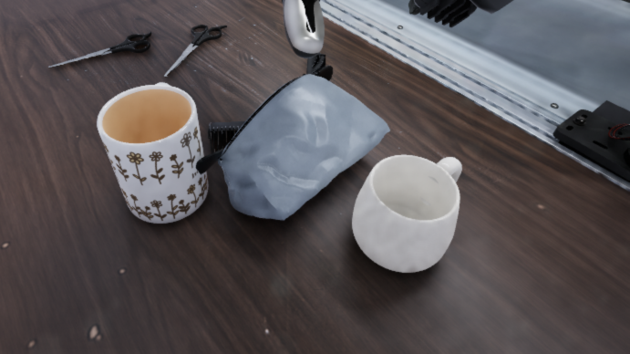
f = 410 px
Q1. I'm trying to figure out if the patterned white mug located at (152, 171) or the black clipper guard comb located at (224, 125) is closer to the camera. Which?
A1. patterned white mug

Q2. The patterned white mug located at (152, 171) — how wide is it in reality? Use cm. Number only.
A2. 8.3

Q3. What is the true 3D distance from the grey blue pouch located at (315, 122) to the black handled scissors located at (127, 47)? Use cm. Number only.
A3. 38.4

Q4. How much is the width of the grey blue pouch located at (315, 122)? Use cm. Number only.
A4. 10.4

